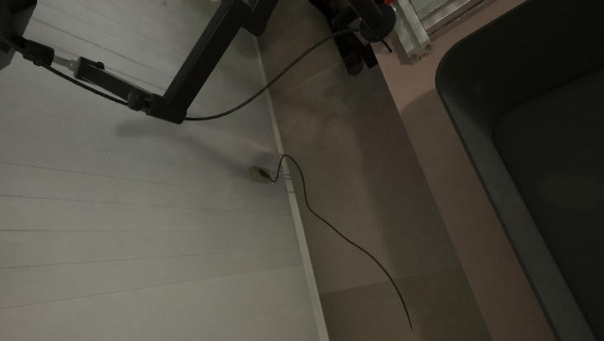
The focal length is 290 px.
How far does the camera sit from the surface at (561,16), in centimetres? Digits only. Answer: 26.6
the camera and the surface at (340,298) more than 60 cm apart? Yes or no? Answer: yes
what depth is the surface at (470,319) at
(Unit: centimetres) Digits only. Answer: 95.6
What is the depth value of the surface at (522,337), in centimetres? Digits only. Answer: 33.7
What's the distance to the surface at (383,170) from the camera position, in centimetres? Digits only. Answer: 123.3
How far off is the surface at (384,266) from whoever took this picture, in centimetres? Digits only. Answer: 116.4
What is the distance between the camera and the surface at (562,304), in centimetres? Digits only. Answer: 25.4
